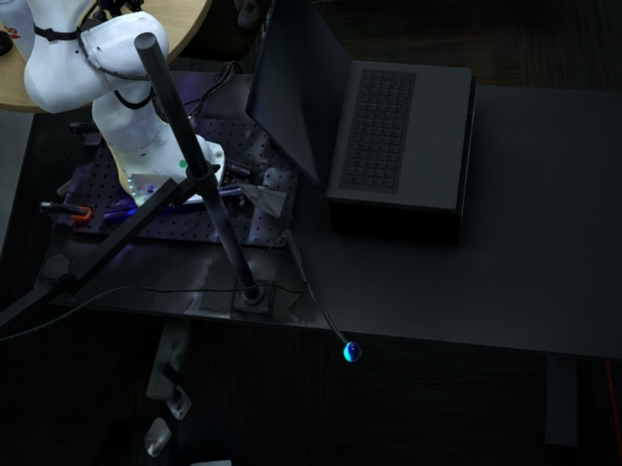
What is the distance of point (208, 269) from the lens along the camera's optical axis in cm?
160.6

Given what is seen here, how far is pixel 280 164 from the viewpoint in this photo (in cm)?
169.5

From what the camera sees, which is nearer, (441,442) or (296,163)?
(296,163)

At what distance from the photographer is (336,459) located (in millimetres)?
2090

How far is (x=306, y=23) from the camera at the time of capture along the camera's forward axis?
1.506 m

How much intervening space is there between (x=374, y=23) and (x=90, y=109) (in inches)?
40.20

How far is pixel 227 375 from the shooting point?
7.339 ft

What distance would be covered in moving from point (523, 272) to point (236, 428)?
3.232 ft

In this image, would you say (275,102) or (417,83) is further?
(417,83)

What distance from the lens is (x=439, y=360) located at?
7.169ft

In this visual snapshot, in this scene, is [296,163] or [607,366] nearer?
[296,163]

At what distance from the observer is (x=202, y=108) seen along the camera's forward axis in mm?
1810

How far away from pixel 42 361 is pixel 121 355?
23.3cm

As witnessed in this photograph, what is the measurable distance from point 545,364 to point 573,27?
46.70 inches

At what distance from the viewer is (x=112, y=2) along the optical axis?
184.3 centimetres

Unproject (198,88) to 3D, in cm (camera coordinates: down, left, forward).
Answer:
(-33.0, 25.8, 184.1)

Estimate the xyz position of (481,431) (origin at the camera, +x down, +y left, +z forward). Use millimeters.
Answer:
(513, -440, 2081)
